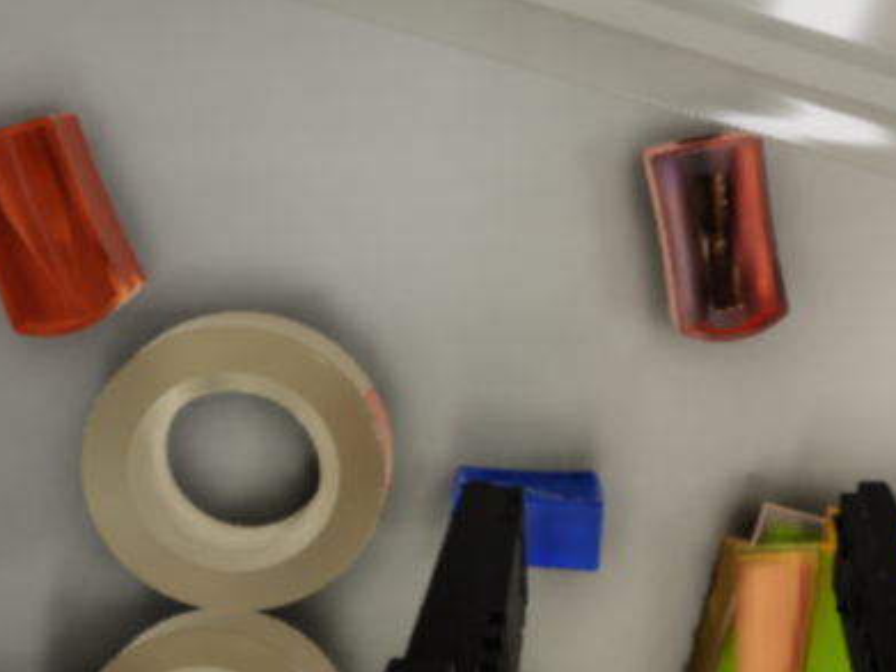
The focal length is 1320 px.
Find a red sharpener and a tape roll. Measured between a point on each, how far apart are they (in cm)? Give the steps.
Red sharpener: pixel (8, 207), depth ≈ 20.9 cm
Tape roll: pixel (191, 576), depth ≈ 22.2 cm
Difference across the image ≈ 6.6 cm
Depth difference = 22.2 - 20.9 = 1.3 cm
Straight-line distance = sqrt(difference across the image^2 + depth difference^2) = sqrt(6.6^2 + 1.3^2) = 6.7 cm
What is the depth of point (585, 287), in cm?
23.2
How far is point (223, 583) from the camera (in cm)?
22.3
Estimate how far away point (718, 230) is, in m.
0.22
